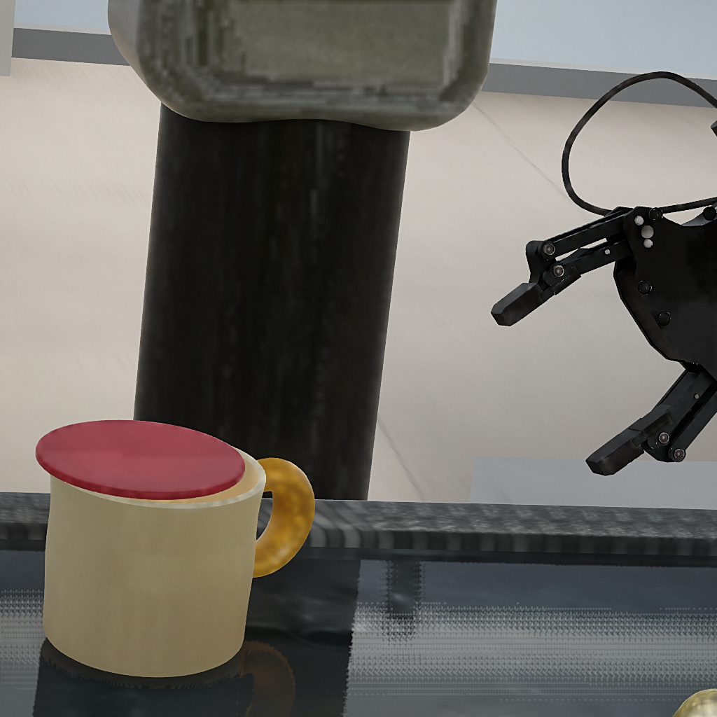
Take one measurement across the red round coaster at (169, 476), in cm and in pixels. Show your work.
Actual span ≈ 8.9 cm
Edge pixels: (35, 451), (244, 467)
Span in the image = √((244 - 35)² + (467 - 451)²) = 210 px
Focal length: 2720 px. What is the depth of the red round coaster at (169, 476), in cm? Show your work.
Depth = focal length · actual span / span in the image = 2720 · 8.9 / 210 = 115.3 cm
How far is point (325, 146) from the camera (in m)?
1.348
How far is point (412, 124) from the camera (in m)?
1.358
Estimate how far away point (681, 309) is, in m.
1.138
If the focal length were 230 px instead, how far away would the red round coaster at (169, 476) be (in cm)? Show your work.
Depth = focal length · actual span / span in the image = 230 · 8.9 / 210 = 9.7 cm
